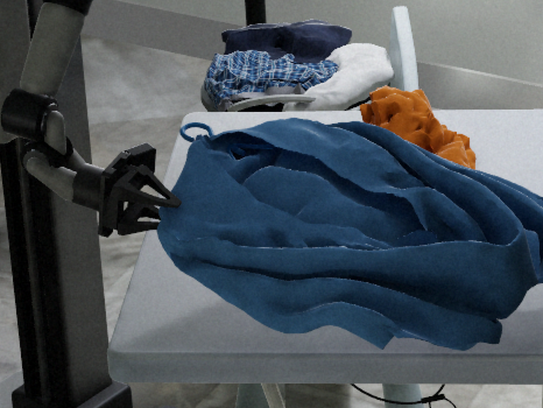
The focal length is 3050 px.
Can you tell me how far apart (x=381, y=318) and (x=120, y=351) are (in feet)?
1.50

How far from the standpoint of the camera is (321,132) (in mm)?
4223

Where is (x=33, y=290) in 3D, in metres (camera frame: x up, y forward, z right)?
(-0.137, 4.812, -0.376)

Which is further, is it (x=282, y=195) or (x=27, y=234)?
(x=27, y=234)

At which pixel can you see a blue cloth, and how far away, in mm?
(390, 269), 3912 mm

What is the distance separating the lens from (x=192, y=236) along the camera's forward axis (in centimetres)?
401.0

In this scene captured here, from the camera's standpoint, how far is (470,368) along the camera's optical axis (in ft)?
13.36

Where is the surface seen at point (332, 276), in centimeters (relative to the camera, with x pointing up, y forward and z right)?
(-9.4, 394.3, 7.9)

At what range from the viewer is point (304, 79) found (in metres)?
5.12

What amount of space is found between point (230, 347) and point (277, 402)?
29.5cm

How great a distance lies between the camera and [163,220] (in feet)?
13.20

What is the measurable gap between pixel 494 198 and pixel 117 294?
73.77 inches

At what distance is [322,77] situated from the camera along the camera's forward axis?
514.6 cm

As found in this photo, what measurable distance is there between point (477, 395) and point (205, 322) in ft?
4.25

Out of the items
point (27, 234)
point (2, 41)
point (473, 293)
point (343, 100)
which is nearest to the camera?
point (473, 293)

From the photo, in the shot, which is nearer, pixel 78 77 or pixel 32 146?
pixel 32 146

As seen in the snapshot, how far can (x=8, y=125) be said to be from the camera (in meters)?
4.04

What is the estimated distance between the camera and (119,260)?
19.371ft
